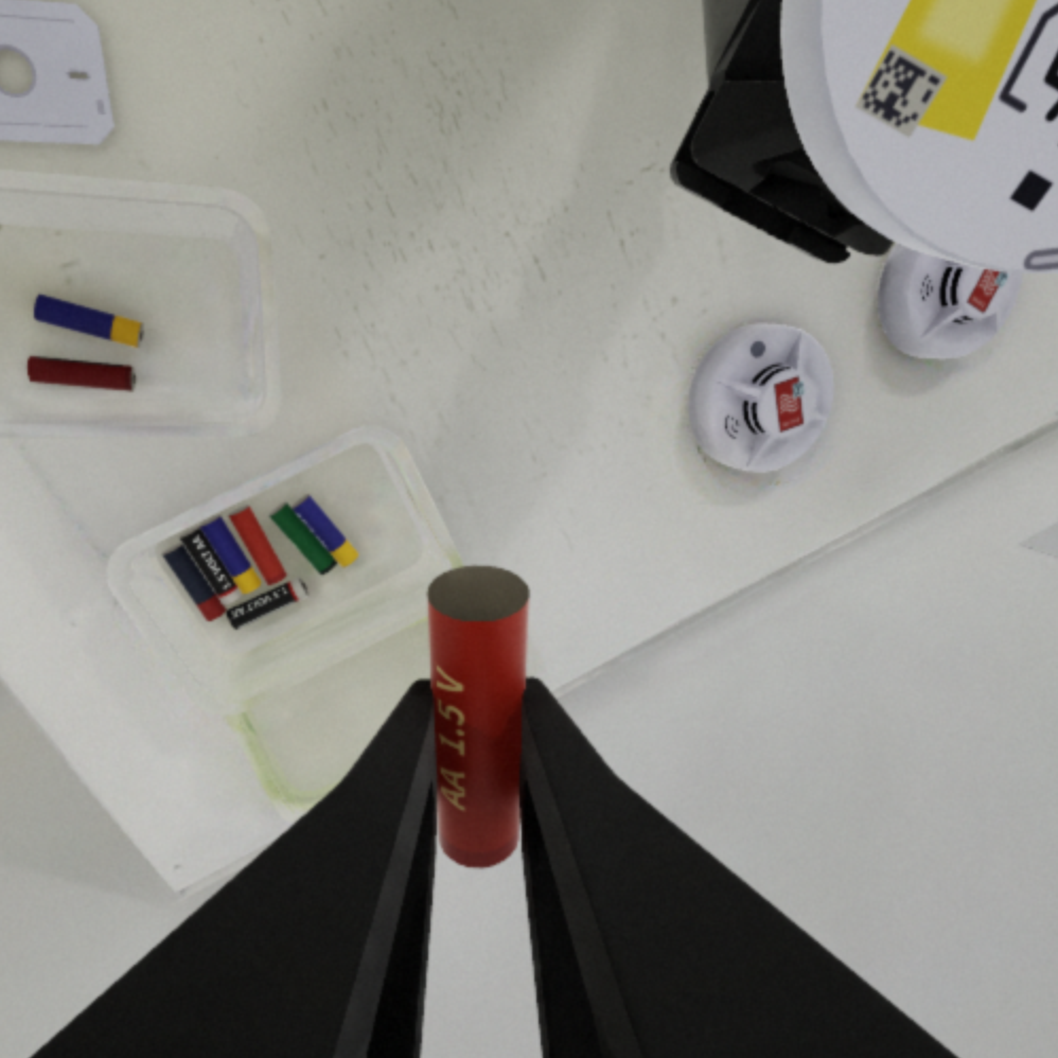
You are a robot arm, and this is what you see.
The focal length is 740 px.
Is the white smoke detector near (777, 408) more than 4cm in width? Yes.
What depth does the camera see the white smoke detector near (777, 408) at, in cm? 47.0cm.
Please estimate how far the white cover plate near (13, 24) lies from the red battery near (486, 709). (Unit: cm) 42.9cm.
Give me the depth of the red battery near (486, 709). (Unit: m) 0.100m.
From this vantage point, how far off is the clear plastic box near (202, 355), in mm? 411mm.
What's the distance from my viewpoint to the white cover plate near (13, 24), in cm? 34.4cm.
